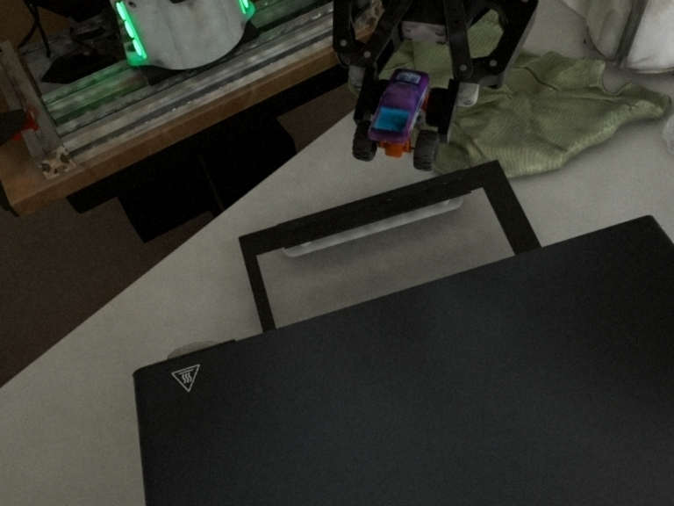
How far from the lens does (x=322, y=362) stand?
1.188 ft

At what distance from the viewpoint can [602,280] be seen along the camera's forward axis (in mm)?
373

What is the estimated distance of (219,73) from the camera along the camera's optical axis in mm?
786

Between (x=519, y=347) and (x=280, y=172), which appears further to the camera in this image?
(x=280, y=172)

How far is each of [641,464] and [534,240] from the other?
11.85 inches

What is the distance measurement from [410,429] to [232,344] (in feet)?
0.395

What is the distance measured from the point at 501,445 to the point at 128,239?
58.75 inches

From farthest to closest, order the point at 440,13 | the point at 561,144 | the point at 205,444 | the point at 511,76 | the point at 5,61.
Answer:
the point at 5,61, the point at 511,76, the point at 561,144, the point at 440,13, the point at 205,444

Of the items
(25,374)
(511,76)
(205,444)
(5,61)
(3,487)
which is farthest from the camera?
(5,61)

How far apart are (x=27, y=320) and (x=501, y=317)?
1481 mm

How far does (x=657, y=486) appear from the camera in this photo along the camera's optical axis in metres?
0.305

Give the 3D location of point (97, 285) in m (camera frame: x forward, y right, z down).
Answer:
(1.580, -0.627, 0.084)

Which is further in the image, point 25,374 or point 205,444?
point 25,374

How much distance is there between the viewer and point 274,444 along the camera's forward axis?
0.337m

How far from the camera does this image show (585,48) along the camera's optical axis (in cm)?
79.3

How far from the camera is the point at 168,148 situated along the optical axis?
0.823 metres

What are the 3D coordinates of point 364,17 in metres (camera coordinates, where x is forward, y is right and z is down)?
(0.854, 0.039, -0.334)

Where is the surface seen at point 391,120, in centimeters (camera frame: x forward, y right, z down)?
(38.0, 3.5, -8.3)

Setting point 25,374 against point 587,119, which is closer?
point 25,374

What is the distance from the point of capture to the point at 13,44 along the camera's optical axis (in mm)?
934

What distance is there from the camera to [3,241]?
169.8 centimetres

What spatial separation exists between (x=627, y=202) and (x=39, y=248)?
1530mm

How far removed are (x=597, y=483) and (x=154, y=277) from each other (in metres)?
0.494
